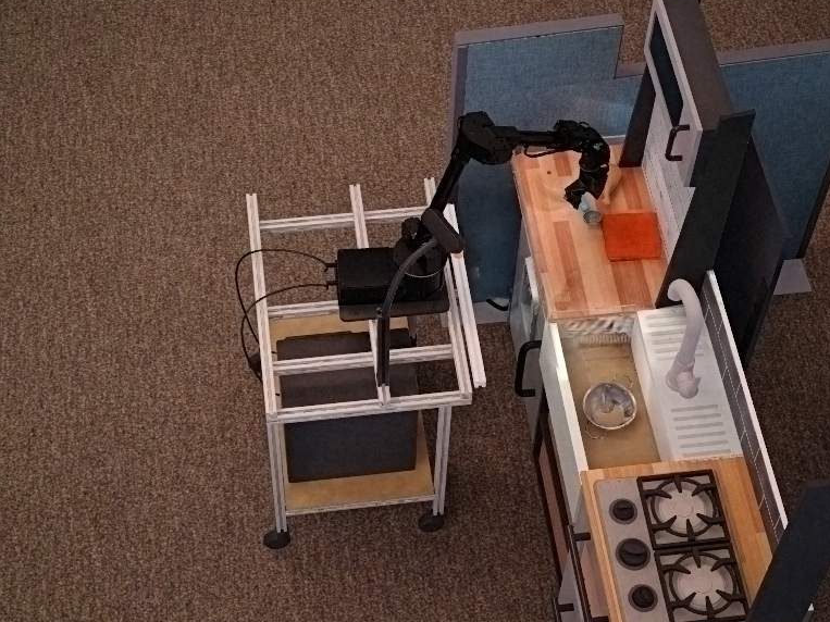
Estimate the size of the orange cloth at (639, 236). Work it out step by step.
Actual span ≈ 10.7 cm
Opposite edges: (603, 238), (660, 235)
Span in the image = sqrt((660 - 603)^2 + (238 - 235)^2) = 57 px
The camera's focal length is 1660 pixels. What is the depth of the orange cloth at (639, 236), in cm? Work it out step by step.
Distance = focal length * actual span / span in the image = 1660 * 10.7 / 57 = 311.6 cm
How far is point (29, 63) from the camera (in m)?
4.099
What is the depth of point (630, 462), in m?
2.962
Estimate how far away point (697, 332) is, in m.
2.812
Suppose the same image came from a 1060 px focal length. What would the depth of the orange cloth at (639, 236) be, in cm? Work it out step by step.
Distance = focal length * actual span / span in the image = 1060 * 10.7 / 57 = 199.0 cm
